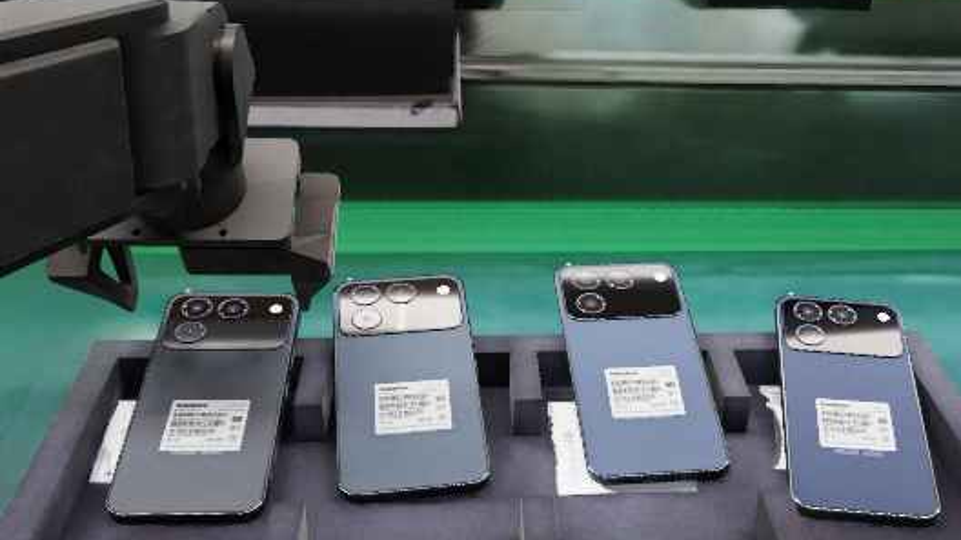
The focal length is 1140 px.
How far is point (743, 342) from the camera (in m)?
0.679
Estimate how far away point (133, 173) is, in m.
0.428
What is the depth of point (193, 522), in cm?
55.3
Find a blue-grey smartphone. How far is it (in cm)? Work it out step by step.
Location: (667, 390)
Edges: (571, 383), (704, 361)
Span in pixels = √((704 - 571)² + (383 - 361)²) = 135 px
Physical span ≈ 7.8 cm
Distance = focal length · physical span / span in pixels = 1140 · 7.8 / 135 = 65.9 cm
